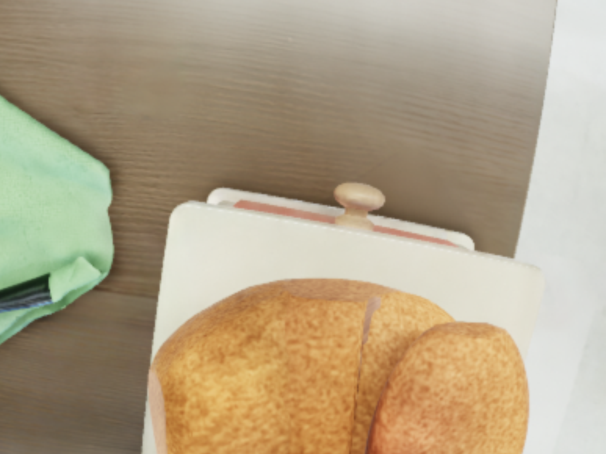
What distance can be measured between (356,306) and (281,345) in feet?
0.069

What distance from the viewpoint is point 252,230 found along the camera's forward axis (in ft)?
0.736

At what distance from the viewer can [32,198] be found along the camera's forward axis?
0.329 m

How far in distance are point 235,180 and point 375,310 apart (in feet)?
0.632

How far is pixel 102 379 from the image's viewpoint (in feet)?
1.140

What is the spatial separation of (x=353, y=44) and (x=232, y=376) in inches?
9.05

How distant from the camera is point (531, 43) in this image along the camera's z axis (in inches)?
12.67

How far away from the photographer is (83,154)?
1.058 feet

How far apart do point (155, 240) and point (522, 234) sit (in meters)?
0.844

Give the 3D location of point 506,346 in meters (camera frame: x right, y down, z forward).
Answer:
(0.047, 0.027, 0.134)

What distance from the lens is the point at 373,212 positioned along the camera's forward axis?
1.098 feet

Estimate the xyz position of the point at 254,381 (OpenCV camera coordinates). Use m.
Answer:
(-0.012, 0.037, 0.143)

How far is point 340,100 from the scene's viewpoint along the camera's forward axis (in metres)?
0.327

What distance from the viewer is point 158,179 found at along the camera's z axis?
332 mm

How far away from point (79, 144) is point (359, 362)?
24.5cm

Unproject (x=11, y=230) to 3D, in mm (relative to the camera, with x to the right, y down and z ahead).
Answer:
(-170, -2, 330)

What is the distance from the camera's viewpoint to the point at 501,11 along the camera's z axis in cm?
32.0

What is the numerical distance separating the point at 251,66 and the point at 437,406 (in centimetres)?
24.0
